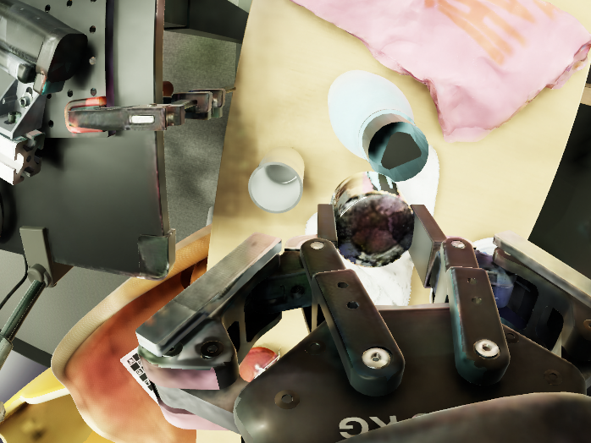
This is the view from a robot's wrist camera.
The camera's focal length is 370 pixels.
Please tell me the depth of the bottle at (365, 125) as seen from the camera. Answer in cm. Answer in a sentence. From the viewpoint of this photo, the bottle at (365, 125) is 20.6 centimeters away.
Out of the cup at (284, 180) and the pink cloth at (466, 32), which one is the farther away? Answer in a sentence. Of the two, the cup at (284, 180) and the pink cloth at (466, 32), the farther is the cup.
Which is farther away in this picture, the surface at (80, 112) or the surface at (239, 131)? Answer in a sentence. In this photo, of the surface at (80, 112) and the surface at (239, 131), the more distant one is the surface at (239, 131).
